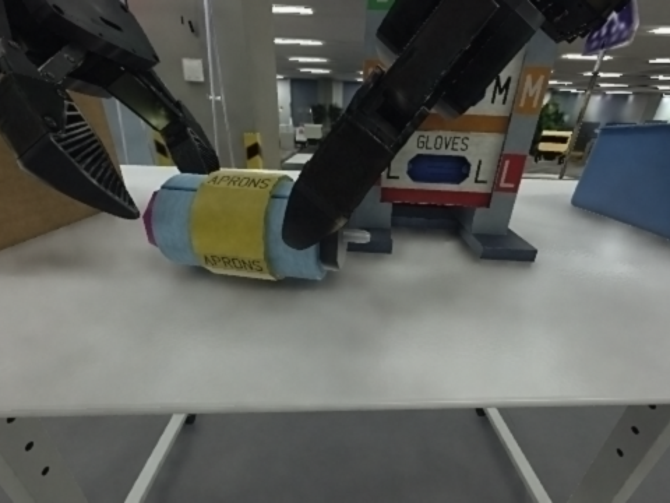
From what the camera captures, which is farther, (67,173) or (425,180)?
(425,180)

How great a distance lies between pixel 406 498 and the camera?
0.757 meters

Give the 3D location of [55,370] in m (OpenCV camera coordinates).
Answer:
(-0.129, 0.056, 0.144)

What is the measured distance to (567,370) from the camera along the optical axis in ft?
0.469

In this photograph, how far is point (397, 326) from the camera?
0.175m

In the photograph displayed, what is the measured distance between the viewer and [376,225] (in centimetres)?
29.0

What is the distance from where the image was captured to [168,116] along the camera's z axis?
255 millimetres

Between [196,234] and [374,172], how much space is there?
0.419 feet

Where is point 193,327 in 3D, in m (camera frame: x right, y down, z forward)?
(-0.080, 0.044, 0.173)

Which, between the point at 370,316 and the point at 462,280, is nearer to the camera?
the point at 370,316

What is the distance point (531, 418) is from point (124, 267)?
48.36 inches

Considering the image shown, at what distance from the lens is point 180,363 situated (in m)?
0.148

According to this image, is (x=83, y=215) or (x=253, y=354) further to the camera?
(x=83, y=215)

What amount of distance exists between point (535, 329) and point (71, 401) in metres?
0.238

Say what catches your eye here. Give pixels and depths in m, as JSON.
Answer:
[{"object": "apron roll", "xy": [176, 217], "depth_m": 0.194}, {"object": "sleeve", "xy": [235, 221], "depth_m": 0.183}, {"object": "large glove box", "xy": [469, 162], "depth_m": 0.261}]

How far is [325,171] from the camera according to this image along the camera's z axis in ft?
0.389

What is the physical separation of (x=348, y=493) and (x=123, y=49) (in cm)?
97.5

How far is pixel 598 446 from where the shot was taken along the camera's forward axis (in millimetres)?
864
